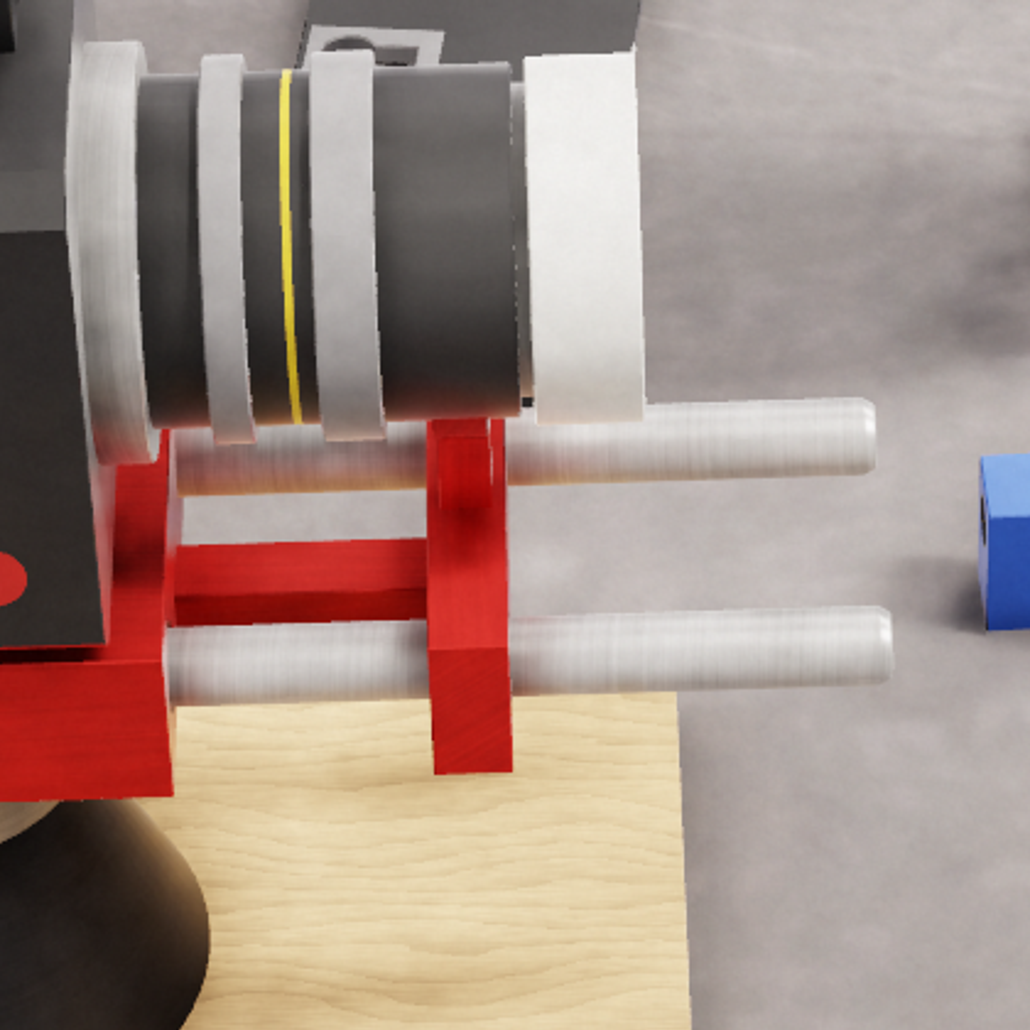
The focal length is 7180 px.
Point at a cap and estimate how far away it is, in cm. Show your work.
Position in the image: (562, 221)
Opposite edges: (578, 54), (590, 423)
Size in the image = sqrt((590 - 578)**2 + (423 - 54)**2) = 369 px
Real size ~ 5.4 cm
Distance = focal length * real size / size in the image = 7180 * 5.4 / 369 = 105.1 cm
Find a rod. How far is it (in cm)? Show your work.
Position in the image: (648, 641)
Opposite edges: (699, 611), (702, 691)
Size in the image = sqrt((702 - 699)**2 + (691 - 611)**2) = 80 px
Real size ~ 1.2 cm
Distance = focal length * real size / size in the image = 7180 * 1.2 / 80 = 107.7 cm
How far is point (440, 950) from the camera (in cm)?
114.7
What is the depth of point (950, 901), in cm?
116.8
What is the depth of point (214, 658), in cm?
107.1
